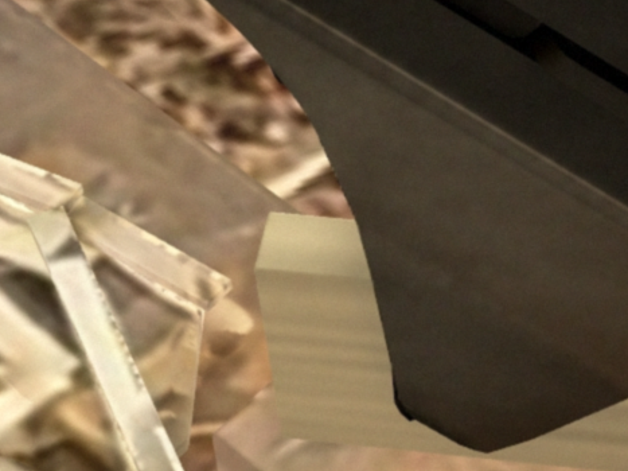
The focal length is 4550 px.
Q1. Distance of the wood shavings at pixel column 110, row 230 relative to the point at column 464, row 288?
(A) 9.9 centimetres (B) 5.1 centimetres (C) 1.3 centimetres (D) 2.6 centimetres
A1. A

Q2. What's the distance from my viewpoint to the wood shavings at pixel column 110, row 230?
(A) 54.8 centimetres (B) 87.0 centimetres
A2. A

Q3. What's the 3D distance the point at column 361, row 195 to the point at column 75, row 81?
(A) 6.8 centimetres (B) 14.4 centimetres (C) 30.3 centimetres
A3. B

